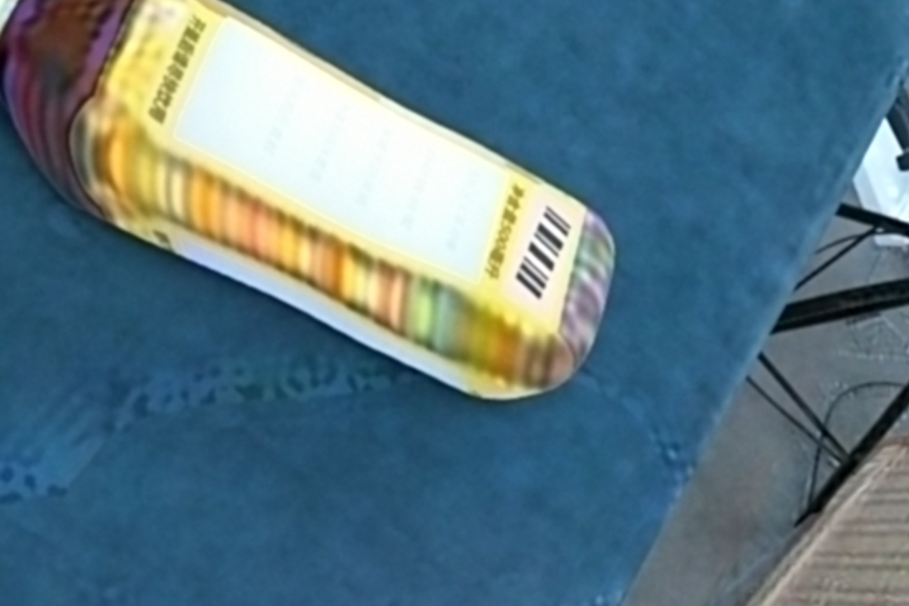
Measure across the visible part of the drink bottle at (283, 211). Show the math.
Actual size ~ 6.7 cm
Edge pixels: (247, 284), (350, 77)
Size in pixels = sqrt((350 - 247)**2 + (284 - 77)**2) = 231 px
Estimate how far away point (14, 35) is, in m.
0.287
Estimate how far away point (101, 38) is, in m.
0.284
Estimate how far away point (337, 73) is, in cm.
31.2
